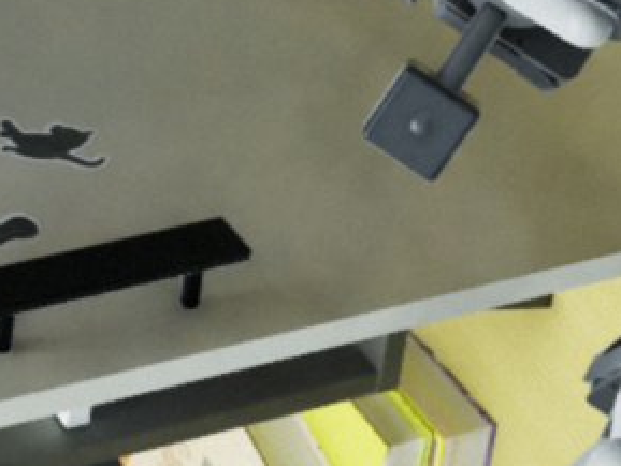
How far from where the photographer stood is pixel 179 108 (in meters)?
2.222

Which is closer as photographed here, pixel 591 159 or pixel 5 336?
pixel 5 336

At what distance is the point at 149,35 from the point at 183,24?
22 millimetres

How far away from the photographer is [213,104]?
2.228m

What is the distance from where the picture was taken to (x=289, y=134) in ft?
7.264

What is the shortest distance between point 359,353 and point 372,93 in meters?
0.449

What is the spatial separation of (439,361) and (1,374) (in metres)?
0.883

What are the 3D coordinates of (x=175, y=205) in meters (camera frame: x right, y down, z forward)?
(-0.065, -0.013, 2.152)

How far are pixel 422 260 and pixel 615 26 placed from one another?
18.4 centimetres

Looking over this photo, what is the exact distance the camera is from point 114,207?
2.145 m

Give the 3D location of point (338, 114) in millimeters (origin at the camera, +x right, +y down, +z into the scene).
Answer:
(14, -59, 2233)

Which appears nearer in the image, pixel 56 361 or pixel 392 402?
pixel 56 361

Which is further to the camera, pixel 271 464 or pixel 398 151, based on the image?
pixel 271 464

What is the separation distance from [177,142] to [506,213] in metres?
0.164

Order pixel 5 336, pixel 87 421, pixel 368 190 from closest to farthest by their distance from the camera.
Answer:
pixel 5 336
pixel 368 190
pixel 87 421

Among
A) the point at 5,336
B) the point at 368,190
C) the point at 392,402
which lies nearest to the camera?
the point at 5,336

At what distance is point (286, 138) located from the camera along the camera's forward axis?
2.211 m

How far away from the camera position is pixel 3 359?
2035mm

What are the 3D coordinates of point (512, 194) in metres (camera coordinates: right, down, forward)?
(0.098, -0.019, 2.193)

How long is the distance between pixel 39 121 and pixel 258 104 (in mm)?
112

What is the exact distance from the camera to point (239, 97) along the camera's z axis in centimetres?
223.6

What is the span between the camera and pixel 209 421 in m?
2.617

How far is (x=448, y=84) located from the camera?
208.4cm
